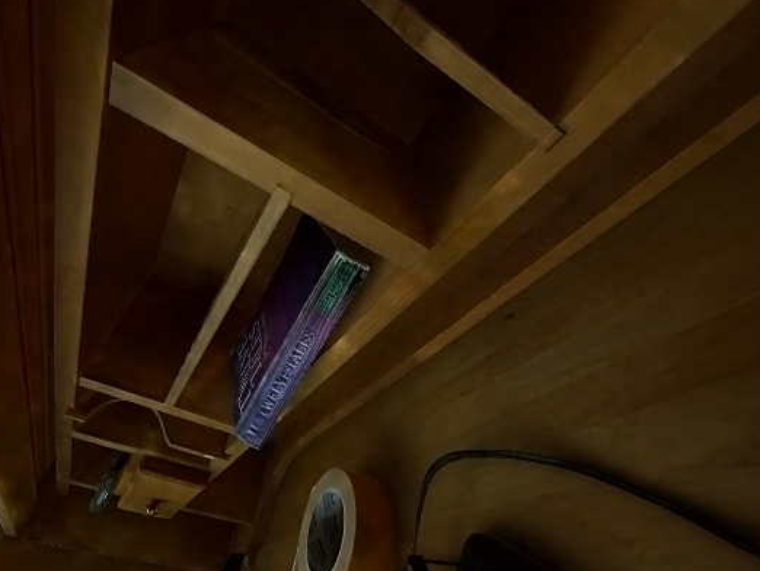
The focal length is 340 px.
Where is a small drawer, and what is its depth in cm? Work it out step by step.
Pixel: (147, 493)
Endpoints: (130, 480), (193, 497)
Apparent size = sqrt((193 - 130)^2 + (497 - 480)^2) = 65 px
Physical size ≈ 8.2 cm
Distance = focal length * physical size / apparent size = 340 * 8.2 / 65 = 42.9 cm
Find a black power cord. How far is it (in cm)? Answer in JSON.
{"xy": [504, 455], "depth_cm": 25.2}
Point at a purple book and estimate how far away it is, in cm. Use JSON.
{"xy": [334, 276], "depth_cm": 22.4}
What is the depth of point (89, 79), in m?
0.137
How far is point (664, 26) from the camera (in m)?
0.111
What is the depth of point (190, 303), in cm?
39.9
